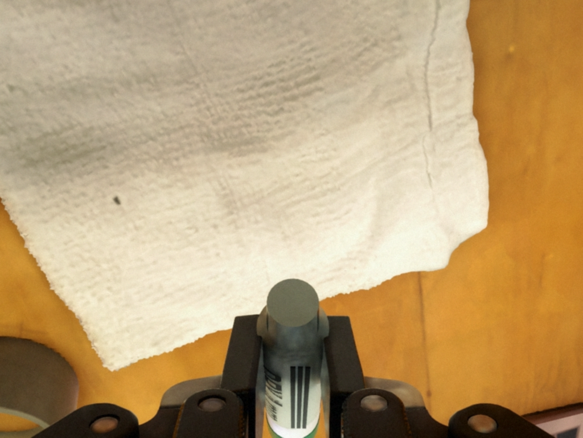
Q: Range to the surface at (x=561, y=370) in mm?
A: 459 mm
Q: Of the surface at (x=317, y=18) and the surface at (x=427, y=361), which lies nearer to the camera?
A: the surface at (x=317, y=18)
Q: How far does the surface at (x=124, y=380) lie from the point of view of this shot in mm?
A: 379 mm
Q: Let me know the depth of the surface at (x=577, y=274). Use mm.
A: 407 mm
Q: Report the depth value at the surface at (x=227, y=336). Use mm.
A: 376 mm
Q: Let me know the depth of the surface at (x=366, y=344). Use mm.
A: 403 mm
Q: Give me the direct distance from the surface at (x=366, y=344) to the surface at (x=561, y=370). Use mm.
A: 157 mm
Q: I'd like to know the distance between the surface at (x=577, y=274) and the surface at (x=227, y=336). Use mm.
A: 221 mm
